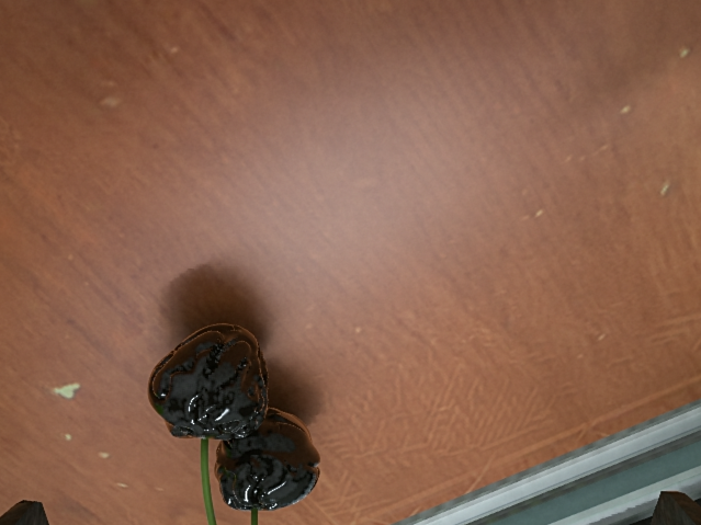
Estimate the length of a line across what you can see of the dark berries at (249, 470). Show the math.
Physical span ≈ 3.1 cm
Edge pixels: (202, 488), (313, 446)
Span in pixels = √((313 - 202)² + (488 - 446)²) = 119 px
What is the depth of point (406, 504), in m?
0.216
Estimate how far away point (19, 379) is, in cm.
18.4
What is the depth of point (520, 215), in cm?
16.2
